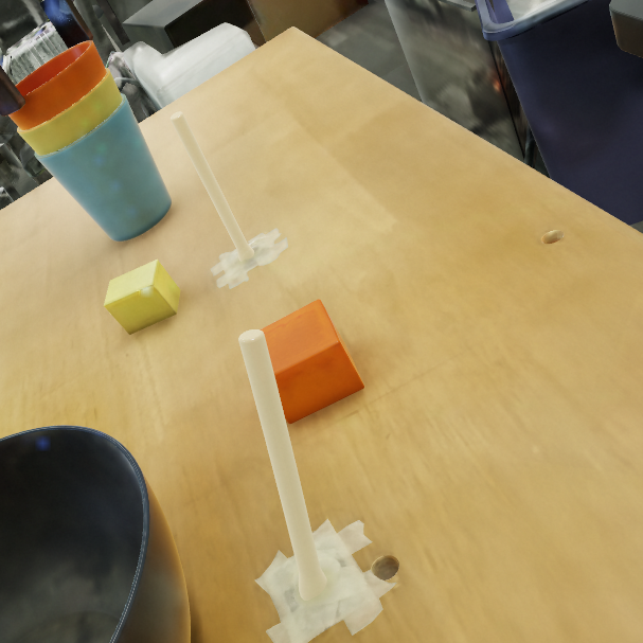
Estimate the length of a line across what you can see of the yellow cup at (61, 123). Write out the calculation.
True span ≈ 7.3 cm
Edges: (29, 146), (117, 86)
Span in pixels = sqrt((117 - 29)^2 + (146 - 86)^2) = 107 px
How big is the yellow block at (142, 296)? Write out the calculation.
True span ≈ 4.5 cm
Edges: (109, 312), (175, 282)
Span in pixels = sqrt((175 - 109)^2 + (312 - 282)^2) = 72 px
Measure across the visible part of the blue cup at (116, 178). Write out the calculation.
True span ≈ 8.2 cm
Edges: (85, 134), (150, 228)
Span in pixels = sqrt((150 - 85)^2 + (228 - 134)^2) = 114 px
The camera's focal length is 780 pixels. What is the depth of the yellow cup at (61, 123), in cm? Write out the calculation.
Depth = focal length * true span / span in pixels = 780 * 7.3 / 107 = 53.2 cm
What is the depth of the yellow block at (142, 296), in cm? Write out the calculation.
Depth = focal length * true span / span in pixels = 780 * 4.5 / 72 = 48.8 cm
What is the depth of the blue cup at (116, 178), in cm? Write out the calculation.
Depth = focal length * true span / span in pixels = 780 * 8.2 / 114 = 56.1 cm
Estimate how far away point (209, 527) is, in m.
0.314
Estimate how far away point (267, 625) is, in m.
0.264
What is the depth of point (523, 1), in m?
1.411
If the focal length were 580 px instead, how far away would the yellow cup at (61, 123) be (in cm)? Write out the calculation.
Depth = focal length * true span / span in pixels = 580 * 7.3 / 107 = 39.6 cm
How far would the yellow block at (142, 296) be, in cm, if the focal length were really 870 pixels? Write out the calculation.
Depth = focal length * true span / span in pixels = 870 * 4.5 / 72 = 54.4 cm
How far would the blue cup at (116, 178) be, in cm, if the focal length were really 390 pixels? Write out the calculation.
Depth = focal length * true span / span in pixels = 390 * 8.2 / 114 = 28.1 cm
